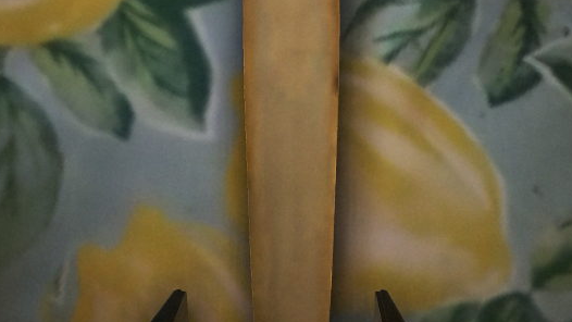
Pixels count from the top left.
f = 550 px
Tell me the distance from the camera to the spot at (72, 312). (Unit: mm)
about 158 mm

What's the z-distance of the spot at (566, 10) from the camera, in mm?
about 158 mm

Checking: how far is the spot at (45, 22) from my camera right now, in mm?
about 163 mm

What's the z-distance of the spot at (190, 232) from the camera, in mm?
about 158 mm

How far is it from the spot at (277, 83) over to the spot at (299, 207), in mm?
about 34 mm

